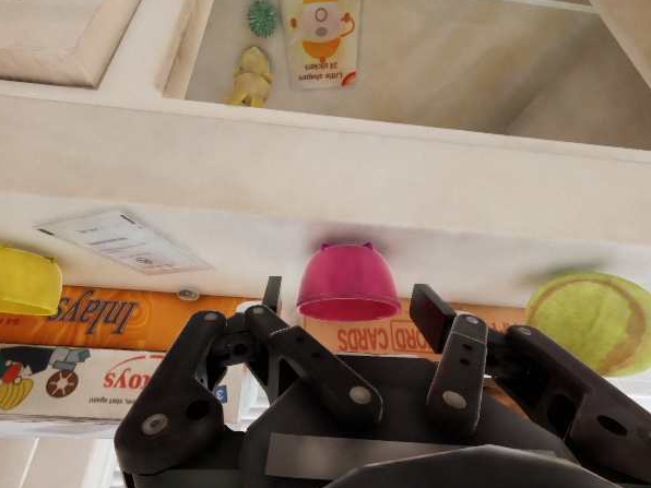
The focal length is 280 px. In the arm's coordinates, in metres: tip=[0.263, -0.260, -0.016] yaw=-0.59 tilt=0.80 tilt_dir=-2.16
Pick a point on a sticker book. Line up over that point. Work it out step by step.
Sticker book: at (307, 10)
Going straight down, the gripper lands at: (343, 264)
Error right in the image ≈ -0.032 m
Error up in the image ≈ -0.041 m (measured in the arm's xy plane; from this camera angle, the point appears above the landing spot)
Image right, in the arm's axes = (cos(yaw), sin(yaw)) = (cos(-0.59), sin(-0.59)) = (0.831, -0.556)
Image up, in the arm's axes = (-sin(yaw), cos(yaw)) = (0.556, 0.831)
Move = error right · image right + error up · image up = -0.032 · (0.831, -0.556) + (-0.041) · (0.556, 0.831) = (-0.049, -0.016) m
Goal = tip + move = (0.263, -0.260) + (-0.049, -0.016) = (0.214, -0.276) m
Length of the move = √((-0.049)² + (-0.016)²) = 0.052 m
Already lined up (within 0.02 m)? 0.052 ≥ 0.02, so no
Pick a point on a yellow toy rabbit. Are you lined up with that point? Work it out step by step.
Yellow toy rabbit: at (245, 86)
Going straight down, the gripper lands at: (343, 264)
Error right in the image ≈ -0.114 m
Error up in the image ≈ -0.099 m (measured in the arm's xy plane; from this camera angle, the point appears above the landing spot)
Image right, in the arm's axes = (cos(yaw), sin(yaw)) = (cos(-0.59), sin(-0.59)) = (0.831, -0.556)
Image up, in the arm's axes = (-sin(yaw), cos(yaw)) = (0.556, 0.831)
Move = error right · image right + error up · image up = -0.114 · (0.831, -0.556) + (-0.099) · (0.556, 0.831) = (-0.150, -0.019) m
Goal = tip + move = (0.263, -0.260) + (-0.150, -0.019) = (0.113, -0.279) m
Length of the move = √((-0.150)² + (-0.019)²) = 0.151 m
Lined up (within 0.02 m)? 0.151 ≥ 0.02, so no
